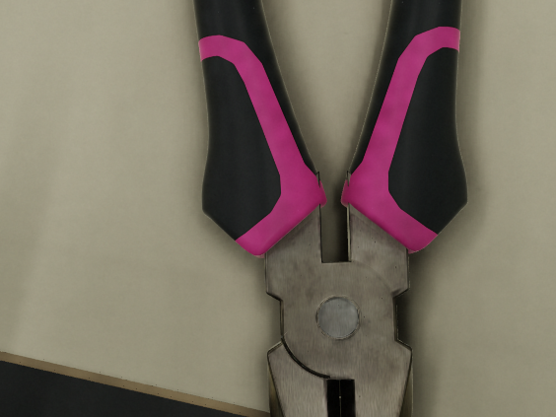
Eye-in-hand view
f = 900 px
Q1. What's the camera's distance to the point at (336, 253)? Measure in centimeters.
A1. About 18.1 centimeters.

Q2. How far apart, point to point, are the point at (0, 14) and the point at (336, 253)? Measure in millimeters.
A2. About 86 millimeters.

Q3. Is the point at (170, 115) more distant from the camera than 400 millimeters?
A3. Nope.

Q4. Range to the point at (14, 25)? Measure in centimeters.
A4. About 18.7 centimeters.

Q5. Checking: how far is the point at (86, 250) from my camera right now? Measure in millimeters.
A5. About 183 millimeters.

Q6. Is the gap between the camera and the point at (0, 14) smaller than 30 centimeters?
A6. Yep.

